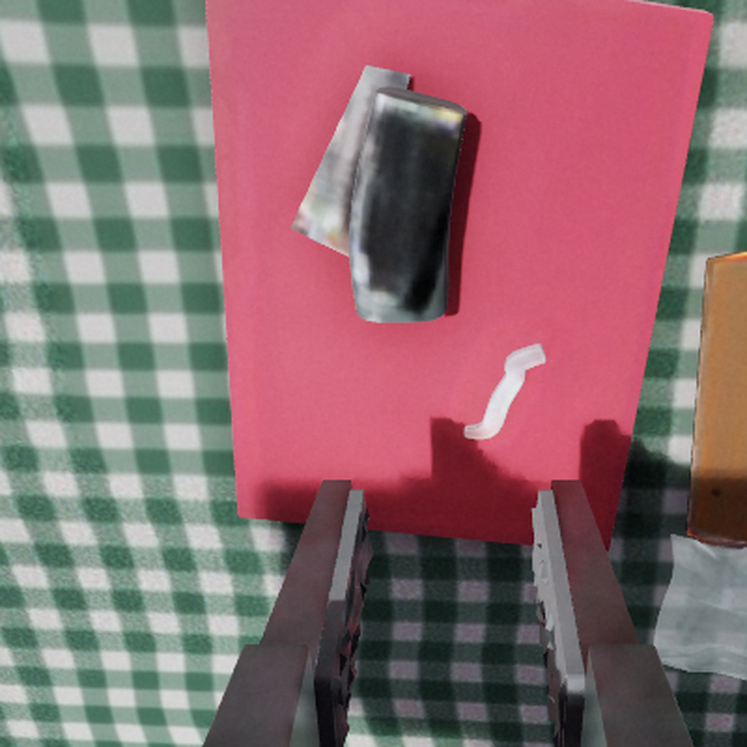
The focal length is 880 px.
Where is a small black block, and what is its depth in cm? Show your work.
Position in the image: (393, 148)
Opposite edges: (364, 318), (389, 69)
Span in pixels = √((389 - 364)² + (318 - 69)²) = 250 px
Real span ≈ 4.6 cm
Depth = focal length · real span / span in pixels = 880 · 4.6 / 250 = 16.2 cm
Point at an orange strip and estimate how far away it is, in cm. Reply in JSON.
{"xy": [731, 505], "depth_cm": 20.6}
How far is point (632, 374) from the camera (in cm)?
18.7
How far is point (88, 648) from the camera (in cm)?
24.3
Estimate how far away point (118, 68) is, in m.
0.171
